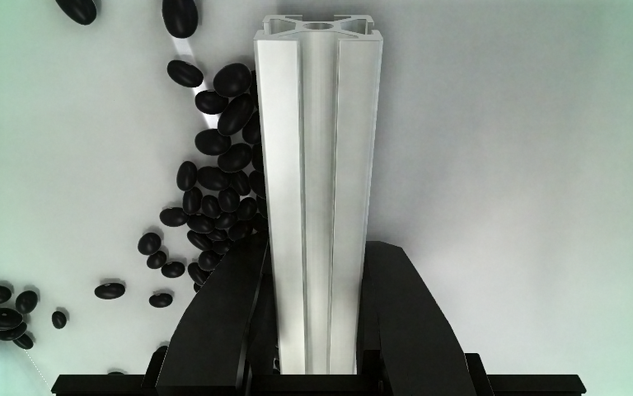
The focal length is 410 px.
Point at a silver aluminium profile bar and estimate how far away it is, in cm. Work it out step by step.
Position in the image: (308, 209)
Edge pixels: (266, 194), (370, 194)
Size in pixels = 370 - 266 = 104 px
Physical size: about 2.0 cm
Distance = focal length * physical size / size in pixels = 410 * 2.0 / 104 = 7.9 cm
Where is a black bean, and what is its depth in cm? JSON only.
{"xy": [227, 217], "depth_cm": 10.8}
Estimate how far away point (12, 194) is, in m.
0.108
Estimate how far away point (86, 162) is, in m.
0.103
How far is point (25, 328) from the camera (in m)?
0.134
